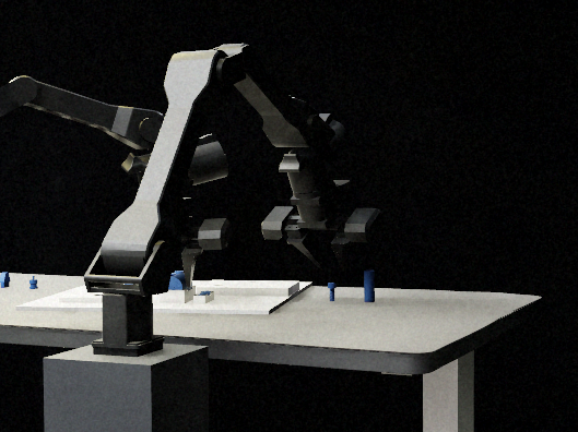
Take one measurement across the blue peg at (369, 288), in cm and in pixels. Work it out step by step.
Physical span ≈ 4.9 cm
Endpoints: (369, 270), (369, 302)
Span in the image = 302 - 270 = 32 px
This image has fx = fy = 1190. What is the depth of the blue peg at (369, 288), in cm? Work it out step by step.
Depth = focal length * physical span / span in the image = 1190 * 4.9 / 32 = 182.2 cm
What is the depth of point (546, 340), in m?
2.27
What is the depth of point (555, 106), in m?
2.24
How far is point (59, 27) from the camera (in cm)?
269.1
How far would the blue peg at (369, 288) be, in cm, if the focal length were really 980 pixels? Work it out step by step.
Depth = focal length * physical span / span in the image = 980 * 4.9 / 32 = 150.1 cm
